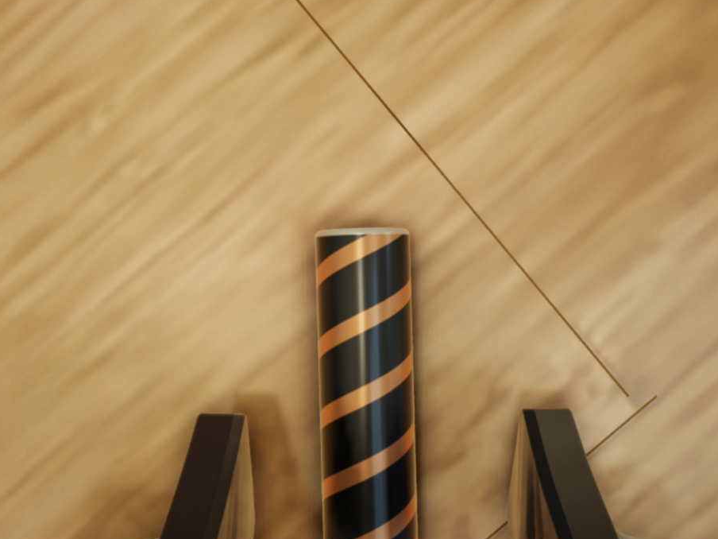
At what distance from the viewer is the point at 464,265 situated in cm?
13.5

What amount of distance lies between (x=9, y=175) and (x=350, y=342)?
0.062 m

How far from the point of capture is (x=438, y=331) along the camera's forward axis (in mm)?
134

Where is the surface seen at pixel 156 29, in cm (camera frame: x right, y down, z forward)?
(-3.2, -3.8, 13.5)

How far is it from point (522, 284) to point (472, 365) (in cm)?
1.5

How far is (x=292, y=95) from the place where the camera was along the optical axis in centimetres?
13.5

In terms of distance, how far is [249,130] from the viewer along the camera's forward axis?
0.442 feet

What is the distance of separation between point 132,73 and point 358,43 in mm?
36

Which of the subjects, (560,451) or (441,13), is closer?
(560,451)

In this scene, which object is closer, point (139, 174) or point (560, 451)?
point (560, 451)

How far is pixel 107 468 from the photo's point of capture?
0.134m

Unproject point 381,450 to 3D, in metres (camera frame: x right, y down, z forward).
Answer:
(0.003, 0.026, 0.120)

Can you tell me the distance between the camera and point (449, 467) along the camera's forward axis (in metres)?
0.134

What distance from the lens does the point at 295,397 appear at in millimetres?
134

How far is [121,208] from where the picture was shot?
135 mm

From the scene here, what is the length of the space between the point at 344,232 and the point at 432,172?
0.022 metres
